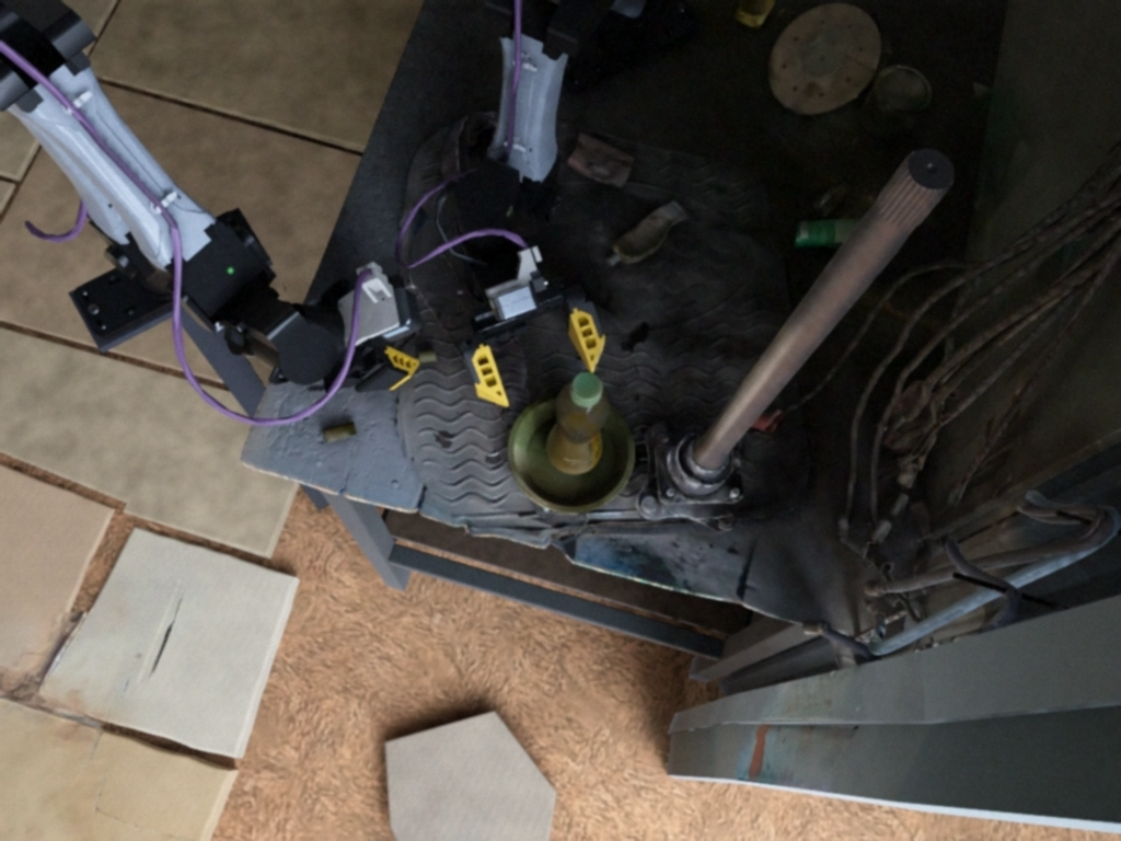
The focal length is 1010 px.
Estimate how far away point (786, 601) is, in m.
1.056
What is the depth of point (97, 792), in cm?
184.5
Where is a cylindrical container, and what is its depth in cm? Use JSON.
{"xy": [903, 105], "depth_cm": 119.8}
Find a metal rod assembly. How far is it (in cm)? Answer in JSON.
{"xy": [878, 238], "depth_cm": 55.6}
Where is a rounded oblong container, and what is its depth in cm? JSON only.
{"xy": [628, 245], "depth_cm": 115.4}
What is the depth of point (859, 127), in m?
1.249
